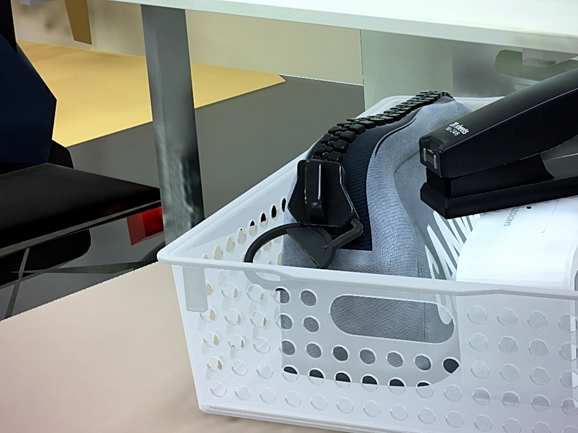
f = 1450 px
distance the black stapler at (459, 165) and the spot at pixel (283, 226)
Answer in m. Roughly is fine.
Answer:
0.08 m
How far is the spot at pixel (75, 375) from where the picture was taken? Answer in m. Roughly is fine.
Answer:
0.69 m
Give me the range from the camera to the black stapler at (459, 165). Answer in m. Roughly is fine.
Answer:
0.64 m
